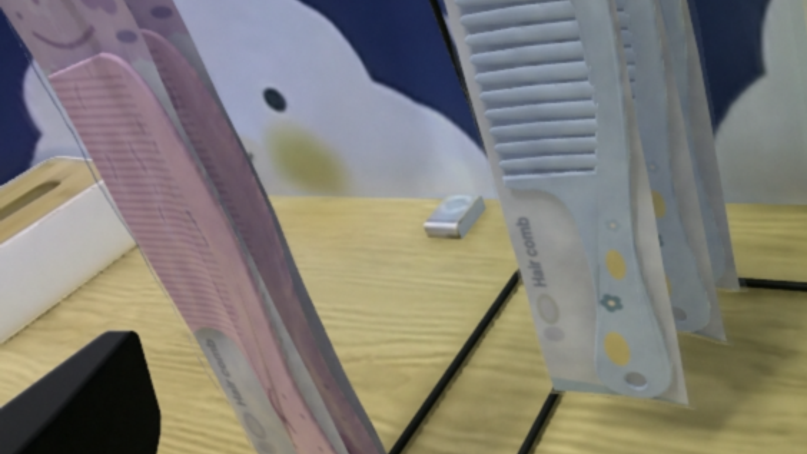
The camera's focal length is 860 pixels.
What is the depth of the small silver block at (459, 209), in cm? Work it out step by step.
Real size ≈ 3.8 cm
Endpoints: (438, 237), (471, 194)
Size in pixels = √((471 − 438)² + (237 − 194)²) = 54 px
Distance from the camera = focal length × real size / size in pixels = 860 × 3.8 / 54 = 60.5 cm
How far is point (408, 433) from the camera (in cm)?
41.2
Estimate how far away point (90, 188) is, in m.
0.662
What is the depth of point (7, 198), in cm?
69.8
